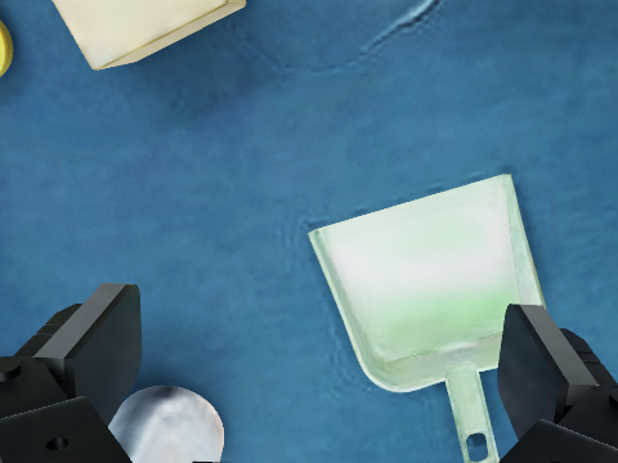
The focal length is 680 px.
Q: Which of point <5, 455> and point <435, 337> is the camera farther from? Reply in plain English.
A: Between point <5, 455> and point <435, 337>, the greater distance from the camera belongs to point <435, 337>.
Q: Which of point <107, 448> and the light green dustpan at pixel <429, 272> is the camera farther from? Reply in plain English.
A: Between point <107, 448> and the light green dustpan at pixel <429, 272>, the greater distance from the camera belongs to the light green dustpan at pixel <429, 272>.
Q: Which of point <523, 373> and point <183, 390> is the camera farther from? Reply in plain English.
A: Between point <523, 373> and point <183, 390>, the greater distance from the camera belongs to point <183, 390>.
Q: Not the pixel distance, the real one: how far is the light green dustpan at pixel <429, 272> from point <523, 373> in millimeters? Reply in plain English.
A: The vector from the light green dustpan at pixel <429, 272> to point <523, 373> has a length of 290 mm.
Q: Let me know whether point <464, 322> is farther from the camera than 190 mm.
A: Yes.
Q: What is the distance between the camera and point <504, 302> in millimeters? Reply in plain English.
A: Relative to the camera, point <504, 302> sits at a depth of 424 mm.
